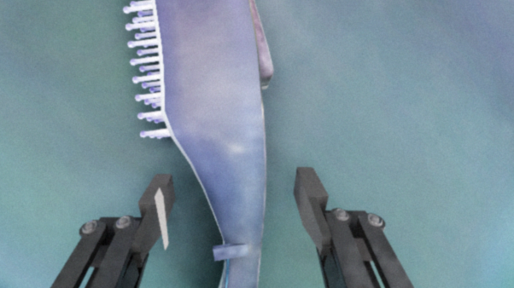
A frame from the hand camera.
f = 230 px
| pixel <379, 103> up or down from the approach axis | up |
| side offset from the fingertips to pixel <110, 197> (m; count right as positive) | -0.06 |
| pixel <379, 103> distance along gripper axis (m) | 0.06 |
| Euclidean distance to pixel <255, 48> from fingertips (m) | 0.06 |
